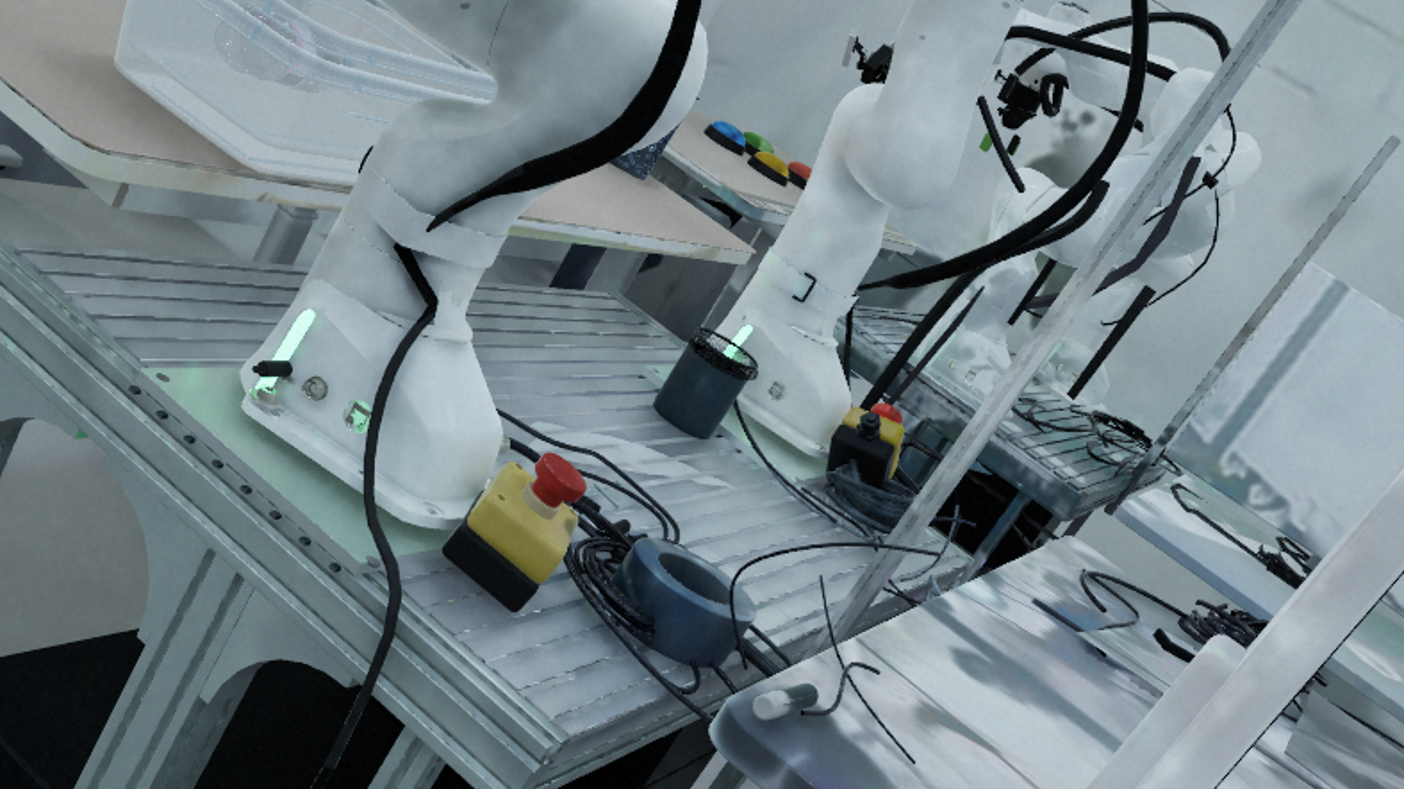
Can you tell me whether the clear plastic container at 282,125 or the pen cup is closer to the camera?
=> clear plastic container
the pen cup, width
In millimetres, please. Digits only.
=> 78
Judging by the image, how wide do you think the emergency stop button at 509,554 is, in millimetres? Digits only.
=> 108
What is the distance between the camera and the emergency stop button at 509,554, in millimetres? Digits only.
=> 1101
